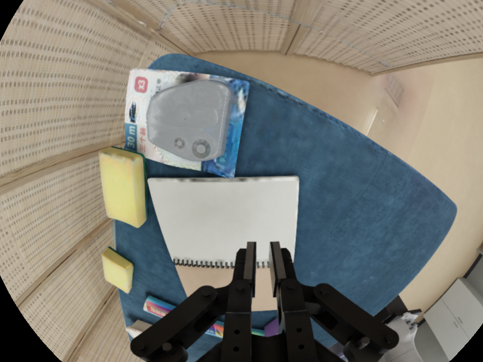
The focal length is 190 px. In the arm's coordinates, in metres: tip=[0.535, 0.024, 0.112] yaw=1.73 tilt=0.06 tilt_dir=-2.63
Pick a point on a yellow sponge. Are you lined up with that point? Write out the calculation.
Yellow sponge: at (117, 174)
Where the gripper would land: (261, 190)
Error right in the image ≈ -0.198 m
Error up in the image ≈ 0.026 m
Image right, in the arm's axes = (cos(yaw), sin(yaw)) = (cos(1.73), sin(1.73)) = (-0.159, 0.987)
Image up, in the arm's axes = (-sin(yaw), cos(yaw)) = (-0.987, -0.159)
Move = error right · image right + error up · image up = -0.198 · (-0.159, 0.987) + 0.026 · (-0.987, -0.159) = (0.006, -0.200) m
Target = tip + move = (0.535, 0.024) + (0.006, -0.200) = (0.541, -0.176) m
Distance to move = √(0.006² + (-0.200)²) = 0.200 m
Lined up (within 0.02 m)? 0.200 ≥ 0.02, so no
